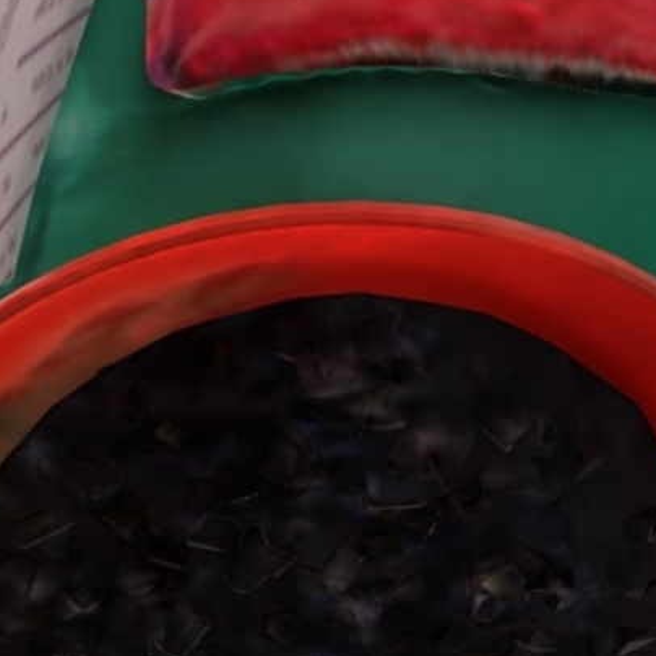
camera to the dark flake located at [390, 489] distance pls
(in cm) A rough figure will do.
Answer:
Roughly 10 centimeters
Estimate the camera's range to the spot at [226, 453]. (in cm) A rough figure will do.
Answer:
Roughly 9 centimeters
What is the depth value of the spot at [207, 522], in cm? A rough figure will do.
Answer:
Roughly 10 centimeters
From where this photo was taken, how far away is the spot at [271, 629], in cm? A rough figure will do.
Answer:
Roughly 10 centimeters
